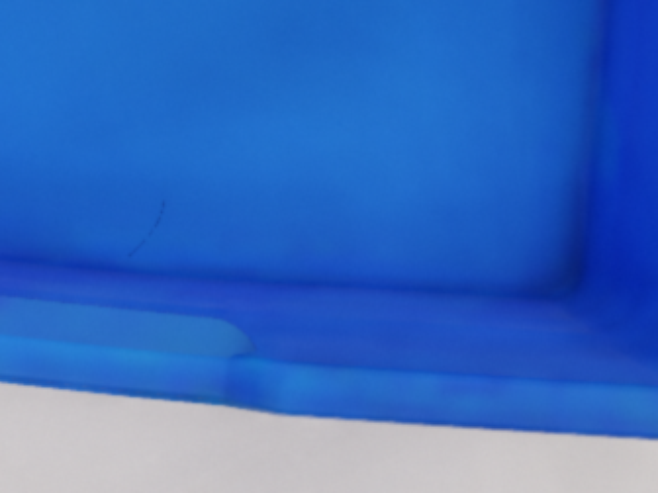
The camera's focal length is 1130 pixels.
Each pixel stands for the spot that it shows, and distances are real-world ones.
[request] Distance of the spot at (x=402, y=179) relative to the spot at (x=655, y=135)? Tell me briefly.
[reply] Around 2.7 inches.
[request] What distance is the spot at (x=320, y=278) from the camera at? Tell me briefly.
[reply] It's about 12.4 inches away.
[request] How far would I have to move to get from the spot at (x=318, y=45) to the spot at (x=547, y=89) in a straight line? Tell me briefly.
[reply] It's about 2.6 inches.
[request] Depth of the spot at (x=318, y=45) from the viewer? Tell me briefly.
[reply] I'd estimate 12.5 inches.
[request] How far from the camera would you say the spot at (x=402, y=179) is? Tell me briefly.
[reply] Roughly 12.6 inches.
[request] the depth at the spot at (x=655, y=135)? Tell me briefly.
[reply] Estimated at 11.7 inches.
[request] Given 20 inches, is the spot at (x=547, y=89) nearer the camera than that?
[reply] yes
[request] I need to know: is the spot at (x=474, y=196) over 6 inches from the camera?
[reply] yes
